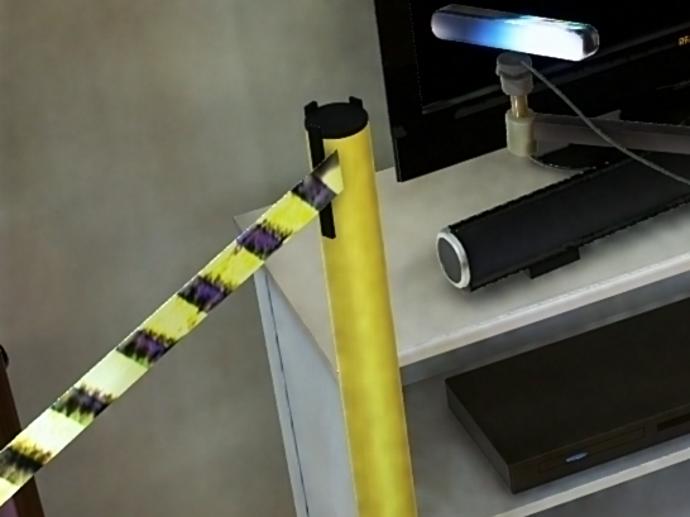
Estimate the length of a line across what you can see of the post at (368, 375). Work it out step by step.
Real span ≈ 6.0 cm
Opposite edges: (340, 379), (399, 372)
Span in pixels = √((399 - 340)² + (379 - 372)²) = 59 px
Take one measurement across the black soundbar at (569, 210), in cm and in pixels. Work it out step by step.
Real span ≈ 7.6 cm
Opposite edges: (558, 182), (583, 245)
Span in pixels = √((583 - 558)² + (245 - 182)²) = 68 px
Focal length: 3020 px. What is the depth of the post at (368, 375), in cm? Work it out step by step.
Distance from the camera = focal length × real span / span in pixels = 3020 × 6.0 / 59 = 307.1 cm
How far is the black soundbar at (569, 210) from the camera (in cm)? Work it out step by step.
Distance from the camera = focal length × real span / span in pixels = 3020 × 7.6 / 68 = 337.5 cm
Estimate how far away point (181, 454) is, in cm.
377.4
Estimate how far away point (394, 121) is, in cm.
343.8
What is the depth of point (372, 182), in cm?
296.0
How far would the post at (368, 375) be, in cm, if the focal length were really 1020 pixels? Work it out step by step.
Distance from the camera = focal length × real span / span in pixels = 1020 × 6.0 / 59 = 103.7 cm
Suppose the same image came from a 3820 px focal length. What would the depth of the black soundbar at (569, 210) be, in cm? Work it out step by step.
Distance from the camera = focal length × real span / span in pixels = 3820 × 7.6 / 68 = 426.9 cm
